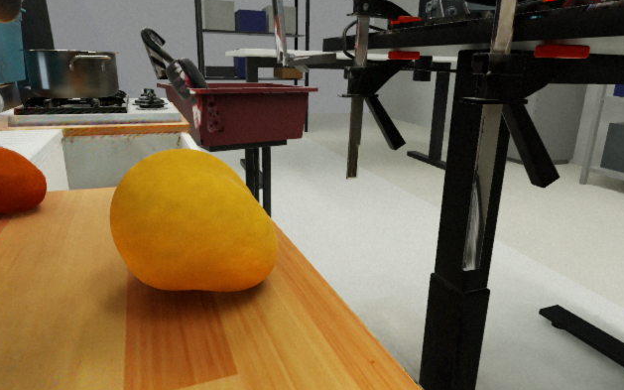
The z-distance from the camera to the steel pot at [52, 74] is 58 cm.
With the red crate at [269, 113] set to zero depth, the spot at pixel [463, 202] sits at -73 cm.
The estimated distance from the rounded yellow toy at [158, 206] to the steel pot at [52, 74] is 56 cm.
